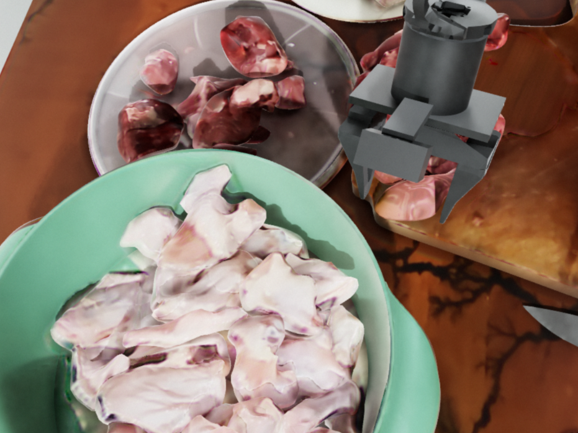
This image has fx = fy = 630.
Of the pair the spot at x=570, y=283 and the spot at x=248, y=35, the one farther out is the spot at x=248, y=35.
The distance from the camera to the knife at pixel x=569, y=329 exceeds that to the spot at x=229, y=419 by 7.6 cm.
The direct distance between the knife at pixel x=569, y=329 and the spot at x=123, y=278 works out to 36.1 cm.
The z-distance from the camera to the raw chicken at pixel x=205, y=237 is 46.8 cm.
